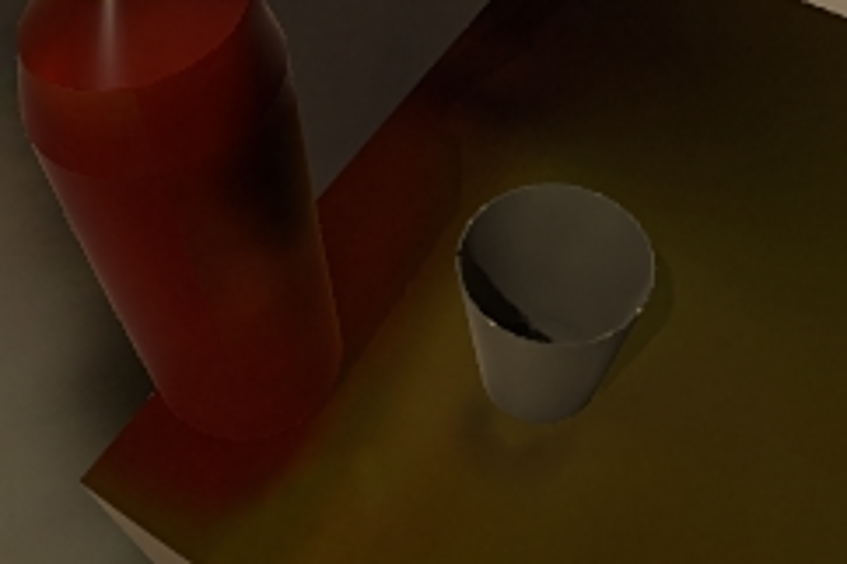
**Question:** Which is further into the scene, the red fire extinguisher or the cup? Tell me briefly.
**Answer:** The cup is further away.

**Question:** Could you tell me the width of the cup in cm? Tell me briefly.
**Answer:** My estimate is 6.7 cm.

